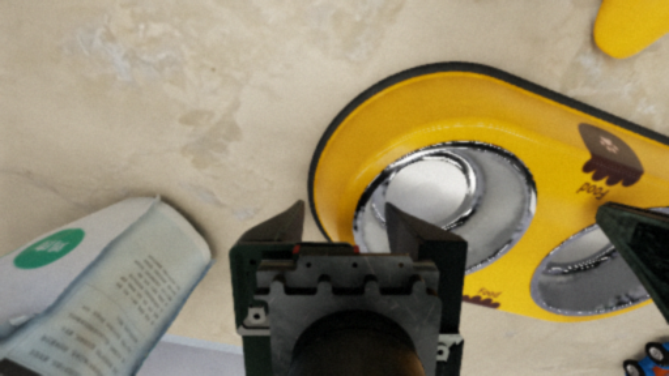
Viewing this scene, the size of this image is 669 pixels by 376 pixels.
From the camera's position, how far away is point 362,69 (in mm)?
180

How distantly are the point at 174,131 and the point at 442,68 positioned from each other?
0.21 m

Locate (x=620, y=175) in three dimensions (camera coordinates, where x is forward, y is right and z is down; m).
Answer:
(0.172, 0.193, -0.008)

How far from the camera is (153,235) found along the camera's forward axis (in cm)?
21.3

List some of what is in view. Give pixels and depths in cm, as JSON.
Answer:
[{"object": "yellow double pet bowl stand", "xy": [416, 101], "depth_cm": 16.7}]

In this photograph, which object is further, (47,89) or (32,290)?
(47,89)

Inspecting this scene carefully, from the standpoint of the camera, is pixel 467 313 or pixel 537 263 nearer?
pixel 537 263

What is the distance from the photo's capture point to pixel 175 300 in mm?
215

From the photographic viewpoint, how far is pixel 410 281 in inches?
4.30

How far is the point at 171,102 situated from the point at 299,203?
124 millimetres

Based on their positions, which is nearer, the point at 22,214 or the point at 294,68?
the point at 294,68

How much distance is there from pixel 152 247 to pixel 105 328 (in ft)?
0.21

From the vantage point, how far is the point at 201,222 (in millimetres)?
255

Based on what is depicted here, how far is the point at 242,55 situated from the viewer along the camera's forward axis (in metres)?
0.18

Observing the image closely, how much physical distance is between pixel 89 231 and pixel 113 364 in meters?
0.10

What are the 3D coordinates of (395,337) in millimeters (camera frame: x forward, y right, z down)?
(99, 24, 58)

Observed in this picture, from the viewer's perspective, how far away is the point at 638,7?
148 millimetres

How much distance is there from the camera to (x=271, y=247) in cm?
12.1
